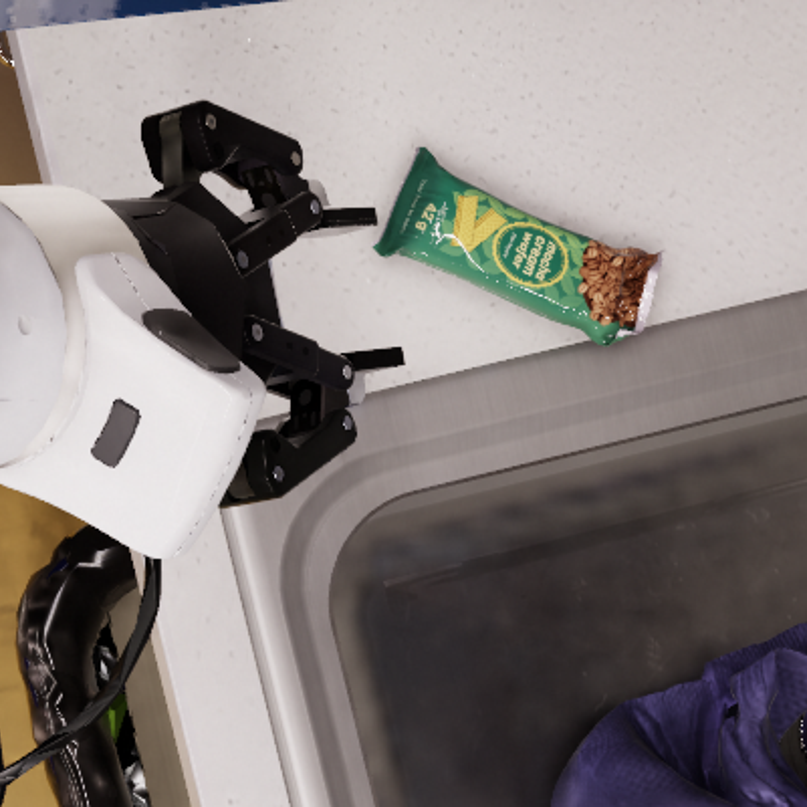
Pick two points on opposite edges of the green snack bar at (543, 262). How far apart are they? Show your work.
Actual span ≈ 12.8 cm
Edge pixels: (395, 198), (649, 309)
Apparent span = √((649 − 395)² + (309 − 198)²) = 277 px
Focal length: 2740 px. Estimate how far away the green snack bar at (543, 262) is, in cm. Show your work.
Distance from the camera = focal length × actual span / apparent span = 2740 × 12.8 / 277 = 126.6 cm
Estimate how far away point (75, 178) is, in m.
1.25
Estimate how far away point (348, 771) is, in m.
1.25
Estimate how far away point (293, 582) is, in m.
1.25
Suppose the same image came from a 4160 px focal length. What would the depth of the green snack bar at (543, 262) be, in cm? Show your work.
Distance from the camera = focal length × actual span / apparent span = 4160 × 12.8 / 277 = 192.2 cm
